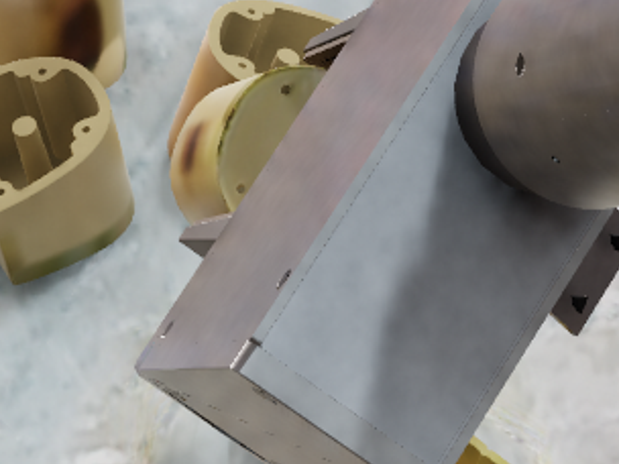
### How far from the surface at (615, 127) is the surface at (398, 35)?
A straight line from the surface at (398, 35) to the surface at (615, 127) would be 4.6 inches long.

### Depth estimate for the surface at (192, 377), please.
The depth of the surface at (192, 377) is 20.2 inches.

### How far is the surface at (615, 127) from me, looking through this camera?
In this image, the depth of the surface at (615, 127) is roughly 16.5 inches.

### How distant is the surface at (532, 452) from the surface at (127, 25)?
The segment joining the surface at (127, 25) and the surface at (532, 452) has a length of 7.5 inches.

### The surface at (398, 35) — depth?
Measured from the camera, the surface at (398, 35) is 20.8 inches away.

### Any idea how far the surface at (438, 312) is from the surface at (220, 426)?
The segment joining the surface at (438, 312) and the surface at (220, 426) has a length of 3.1 inches.

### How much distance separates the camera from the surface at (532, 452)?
Along the camera's viewing axis, the surface at (532, 452) is 28.8 inches out.

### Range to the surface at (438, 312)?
The depth of the surface at (438, 312) is 19.2 inches.

